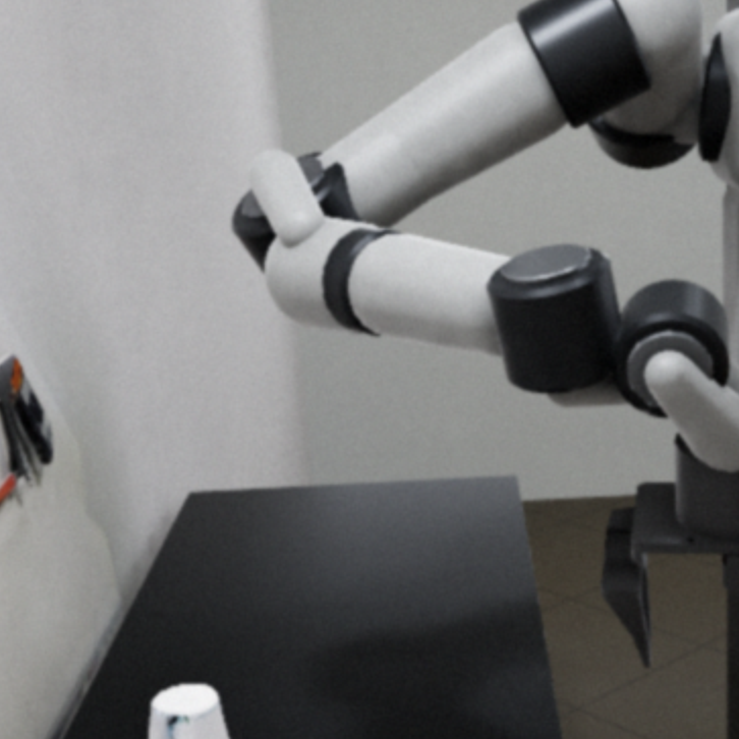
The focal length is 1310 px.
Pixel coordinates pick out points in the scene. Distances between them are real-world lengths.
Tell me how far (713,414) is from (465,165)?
31.7 centimetres

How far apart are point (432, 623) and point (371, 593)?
116 millimetres

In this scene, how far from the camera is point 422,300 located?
0.718m

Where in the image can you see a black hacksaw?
(13,387)

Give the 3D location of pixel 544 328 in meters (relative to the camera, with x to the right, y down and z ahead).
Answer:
(0.086, -0.020, 0.641)

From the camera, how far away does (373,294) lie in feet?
2.467

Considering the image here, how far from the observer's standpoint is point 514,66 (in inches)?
34.06

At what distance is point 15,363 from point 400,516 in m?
0.634

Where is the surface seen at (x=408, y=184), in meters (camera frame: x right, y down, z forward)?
(0.026, -0.124, 0.885)

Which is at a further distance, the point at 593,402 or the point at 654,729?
the point at 654,729

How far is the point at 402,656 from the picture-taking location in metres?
1.291

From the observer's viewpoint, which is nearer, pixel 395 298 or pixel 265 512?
pixel 395 298

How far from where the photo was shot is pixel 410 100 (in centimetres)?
88.9

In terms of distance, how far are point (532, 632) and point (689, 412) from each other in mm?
733

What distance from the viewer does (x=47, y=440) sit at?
50.88 inches

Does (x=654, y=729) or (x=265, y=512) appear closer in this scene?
(x=265, y=512)

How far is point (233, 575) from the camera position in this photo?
1549mm

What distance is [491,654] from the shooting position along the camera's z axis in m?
1.279
